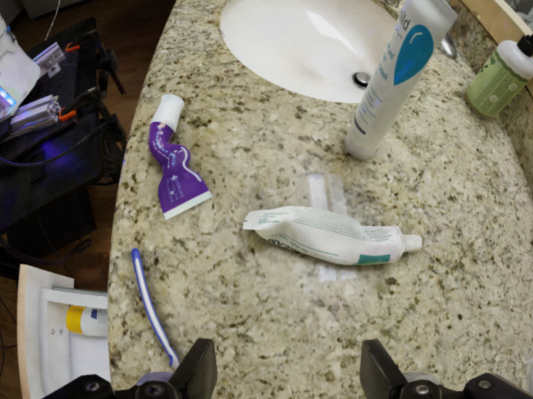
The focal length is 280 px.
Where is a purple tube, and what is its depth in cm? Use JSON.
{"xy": [173, 195], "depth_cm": 26.0}
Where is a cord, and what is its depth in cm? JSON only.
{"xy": [1, 160], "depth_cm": 30.9}
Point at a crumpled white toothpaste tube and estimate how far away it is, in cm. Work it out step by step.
Pixel: (303, 228)
Edge pixels: (245, 218), (403, 252)
Span in pixels = √((403 − 245)² + (252 − 218)²) = 162 px
Physical span ≈ 14.2 cm
Distance from the camera = focal length × physical span ÷ span in pixels = 280 × 14.2 ÷ 162 = 24.5 cm
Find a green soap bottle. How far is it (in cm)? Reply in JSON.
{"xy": [516, 67], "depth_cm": 26.3}
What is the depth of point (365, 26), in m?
0.57
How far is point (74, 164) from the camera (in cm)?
39.0
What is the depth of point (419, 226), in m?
0.28
